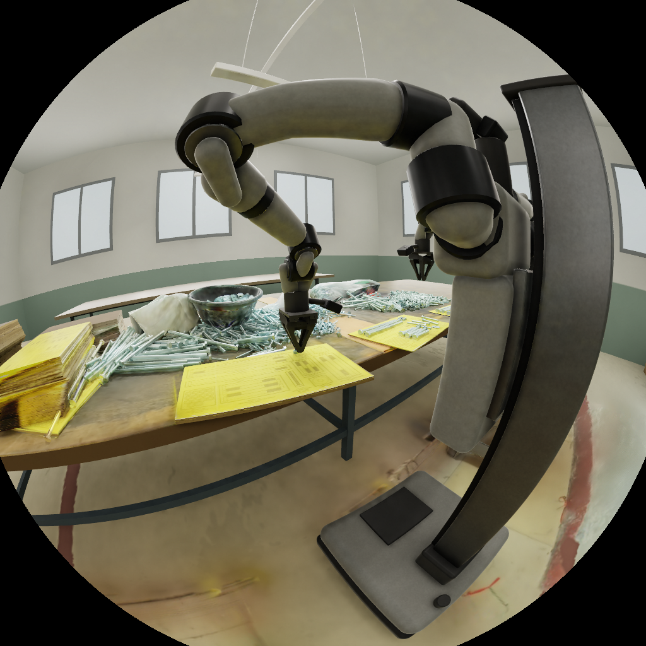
What's the distance from my viewpoint to the yellow template card near (248, 387)? Round it.
~44 cm

What's the distance from my viewpoint to the spot at (455, 289)? Round it.
~29 cm

What's the distance from my viewpoint to the spot at (146, 404)? Round it.
~36 cm

What's the distance from my viewpoint to the spot at (291, 508)? Round it.
~80 cm

What's the distance from my viewpoint to the spot at (417, 198)? Round it.
~20 cm

What's the distance from my viewpoint to the spot at (231, 551)? Round it.
~56 cm

